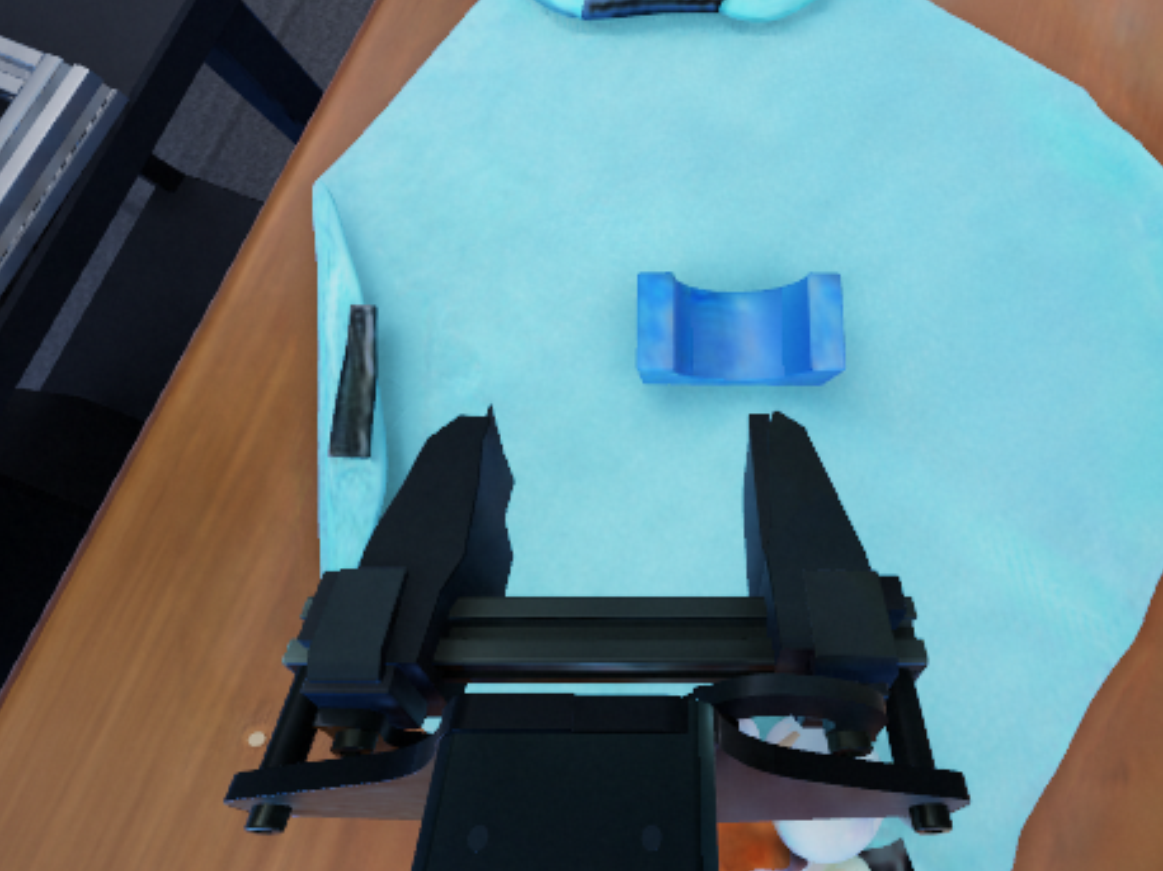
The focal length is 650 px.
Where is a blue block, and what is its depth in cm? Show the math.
Location: (694, 326)
Opposite edges: (637, 328), (843, 328)
Size in pixels = 843 - 637 = 206 px
True size ≈ 5.9 cm
Depth = focal length * true size / size in pixels = 650 * 5.9 / 206 = 18.6 cm
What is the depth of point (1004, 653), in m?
0.196
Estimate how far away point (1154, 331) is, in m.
0.216
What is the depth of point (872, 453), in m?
0.208
